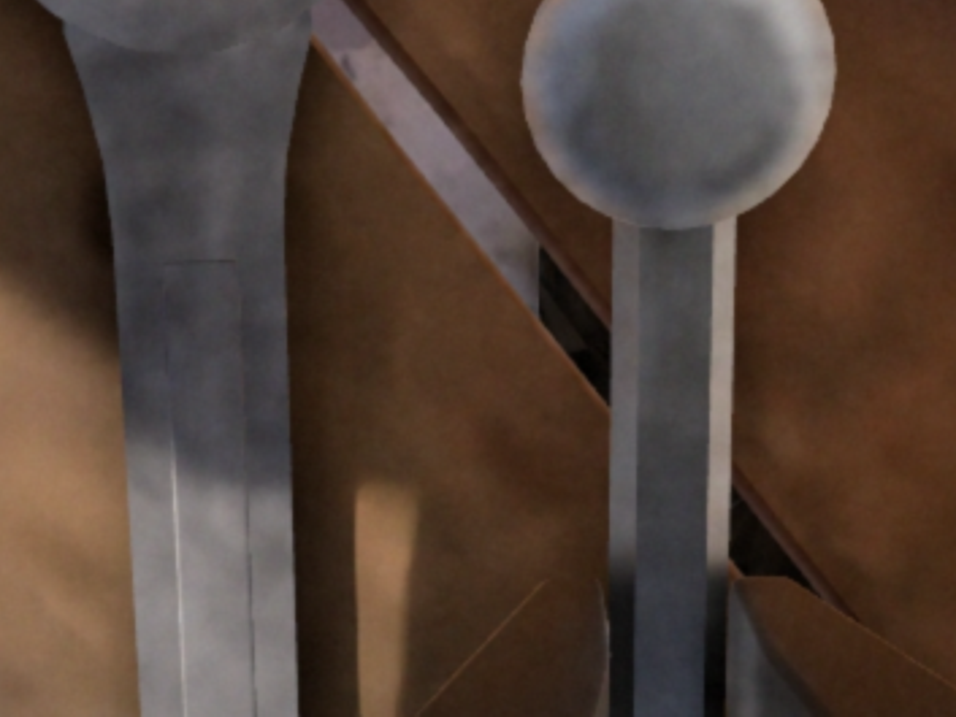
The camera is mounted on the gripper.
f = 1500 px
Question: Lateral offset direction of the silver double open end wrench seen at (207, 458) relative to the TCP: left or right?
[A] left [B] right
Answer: A

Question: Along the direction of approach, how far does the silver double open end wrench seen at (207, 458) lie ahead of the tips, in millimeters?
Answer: 17 millimeters.

